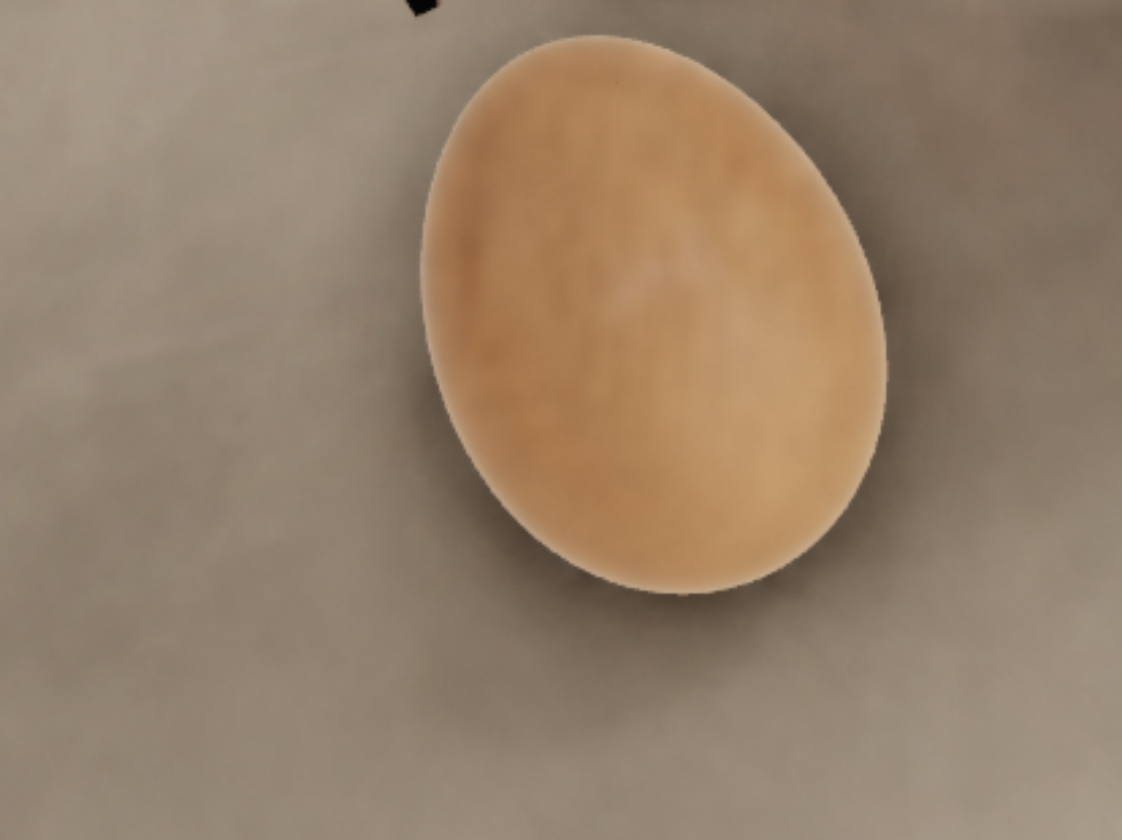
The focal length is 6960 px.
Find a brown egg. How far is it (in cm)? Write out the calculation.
Position in the image: (611, 210)
Endpoints: (518, 57), (775, 570)
Size in pixels = sqrt((775 - 518)**2 + (570 - 57)**2) = 574 px
True size ~ 5.1 cm
Distance from the camera = focal length * true size / size in pixels = 6960 * 5.1 / 574 = 61.8 cm
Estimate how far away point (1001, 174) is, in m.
0.64
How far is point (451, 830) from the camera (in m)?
0.63
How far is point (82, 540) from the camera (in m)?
0.64
